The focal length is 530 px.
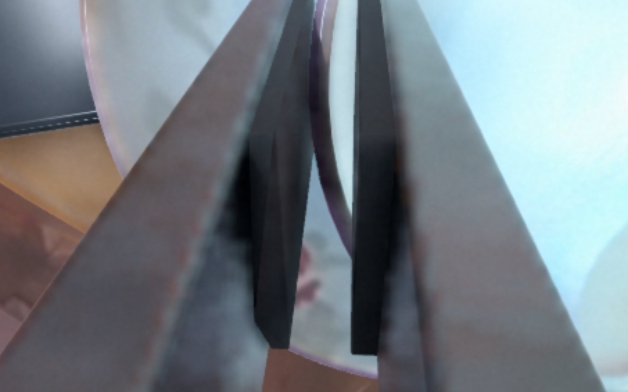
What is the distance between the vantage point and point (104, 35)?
0.409 ft

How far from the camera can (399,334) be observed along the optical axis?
1.40 inches

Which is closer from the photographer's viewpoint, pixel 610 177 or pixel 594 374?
pixel 594 374

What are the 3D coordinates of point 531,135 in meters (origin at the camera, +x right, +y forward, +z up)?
(0.058, 0.139, 0.016)

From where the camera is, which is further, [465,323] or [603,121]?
[603,121]

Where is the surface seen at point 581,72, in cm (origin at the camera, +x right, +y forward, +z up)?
(7.0, 13.6, 3.2)

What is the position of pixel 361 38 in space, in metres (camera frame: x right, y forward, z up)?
(0.005, 0.060, 0.018)

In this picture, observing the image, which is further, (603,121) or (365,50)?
(603,121)

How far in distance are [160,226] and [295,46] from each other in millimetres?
33

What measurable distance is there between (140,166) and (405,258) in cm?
2.0

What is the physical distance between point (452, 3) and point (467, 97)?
0.077 ft

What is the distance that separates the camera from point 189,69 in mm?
144

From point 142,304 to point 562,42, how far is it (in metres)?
0.135

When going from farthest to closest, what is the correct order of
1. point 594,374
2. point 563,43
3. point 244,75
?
point 563,43 → point 244,75 → point 594,374

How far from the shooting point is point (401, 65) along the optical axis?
0.051 metres

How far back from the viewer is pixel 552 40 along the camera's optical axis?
0.434 feet

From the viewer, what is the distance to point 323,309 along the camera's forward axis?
0.162 m

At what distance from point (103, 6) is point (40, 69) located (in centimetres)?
3.5

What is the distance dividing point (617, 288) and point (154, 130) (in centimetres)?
12.1

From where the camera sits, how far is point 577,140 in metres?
0.139

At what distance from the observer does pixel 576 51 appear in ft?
0.439

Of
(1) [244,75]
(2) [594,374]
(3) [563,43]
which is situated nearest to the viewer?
(2) [594,374]

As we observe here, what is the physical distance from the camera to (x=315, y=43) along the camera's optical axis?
0.074 m
